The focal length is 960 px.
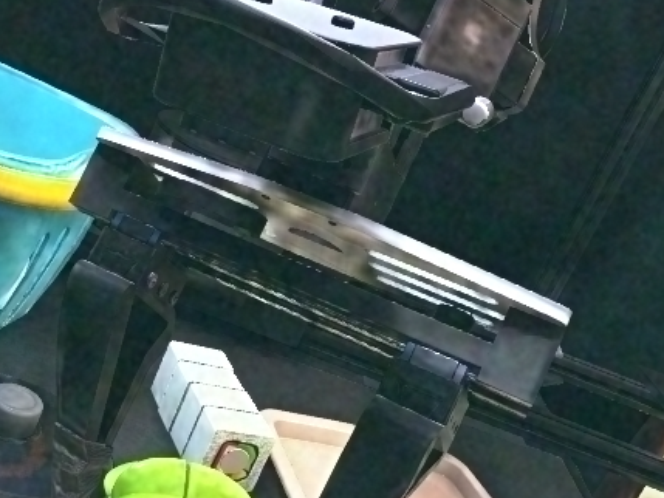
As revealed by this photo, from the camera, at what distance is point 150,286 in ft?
0.950

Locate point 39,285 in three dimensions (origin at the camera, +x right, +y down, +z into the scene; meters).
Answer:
(-0.171, 0.021, 0.543)

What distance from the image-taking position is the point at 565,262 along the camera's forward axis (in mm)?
900

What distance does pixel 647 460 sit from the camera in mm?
768

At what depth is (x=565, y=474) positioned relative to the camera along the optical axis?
2.380 feet

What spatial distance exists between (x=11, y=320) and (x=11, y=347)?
0.062 feet

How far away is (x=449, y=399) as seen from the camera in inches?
10.33

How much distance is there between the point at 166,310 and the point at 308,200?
75 millimetres

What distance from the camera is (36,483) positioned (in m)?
0.412

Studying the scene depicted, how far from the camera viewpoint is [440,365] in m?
0.266

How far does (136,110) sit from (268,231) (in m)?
0.629

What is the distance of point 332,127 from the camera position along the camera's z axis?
0.651ft

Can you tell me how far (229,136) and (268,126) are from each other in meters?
0.510

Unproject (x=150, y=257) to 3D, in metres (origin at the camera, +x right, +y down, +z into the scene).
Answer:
(-0.055, 0.003, 0.285)

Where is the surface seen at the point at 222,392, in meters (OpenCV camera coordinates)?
(-0.061, 0.079, 0.524)

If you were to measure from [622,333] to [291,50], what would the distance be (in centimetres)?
87.2

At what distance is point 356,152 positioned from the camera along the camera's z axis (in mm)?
212
